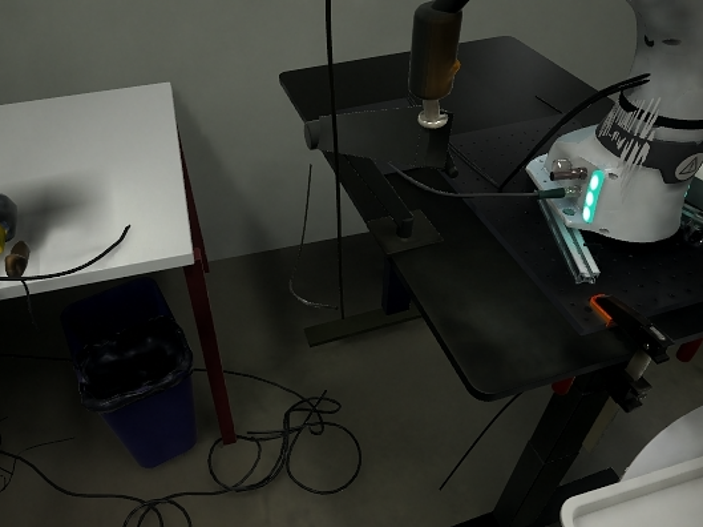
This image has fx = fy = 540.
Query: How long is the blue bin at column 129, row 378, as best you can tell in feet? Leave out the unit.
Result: 1.6
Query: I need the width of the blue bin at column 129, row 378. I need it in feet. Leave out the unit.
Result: 0.9
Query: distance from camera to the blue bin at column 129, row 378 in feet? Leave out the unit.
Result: 4.2
